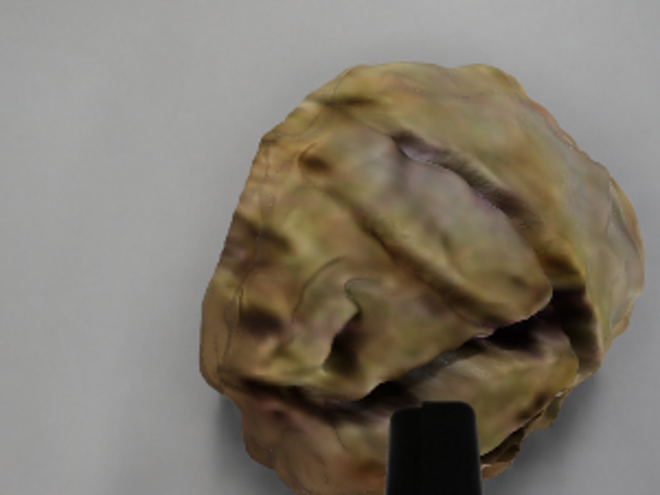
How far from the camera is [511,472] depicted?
0.501 ft

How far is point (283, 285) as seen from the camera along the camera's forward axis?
5.00 inches

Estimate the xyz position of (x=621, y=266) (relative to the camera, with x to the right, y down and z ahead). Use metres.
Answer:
(0.046, 0.003, 0.127)

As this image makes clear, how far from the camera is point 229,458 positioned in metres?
0.16

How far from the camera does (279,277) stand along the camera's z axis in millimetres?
129

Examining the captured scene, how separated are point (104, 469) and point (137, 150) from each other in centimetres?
6.6

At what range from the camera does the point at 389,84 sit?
136 mm

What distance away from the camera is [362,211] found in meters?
0.12

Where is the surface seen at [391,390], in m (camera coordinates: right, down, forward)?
(0.009, 0.022, 0.125)

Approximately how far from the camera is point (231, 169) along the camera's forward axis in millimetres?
179

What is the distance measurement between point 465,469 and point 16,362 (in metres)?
0.12

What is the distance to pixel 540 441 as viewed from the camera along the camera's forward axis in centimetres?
15.4

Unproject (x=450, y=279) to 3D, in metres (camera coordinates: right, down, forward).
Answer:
(0.018, 0.005, 0.119)

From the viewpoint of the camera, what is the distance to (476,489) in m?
0.08
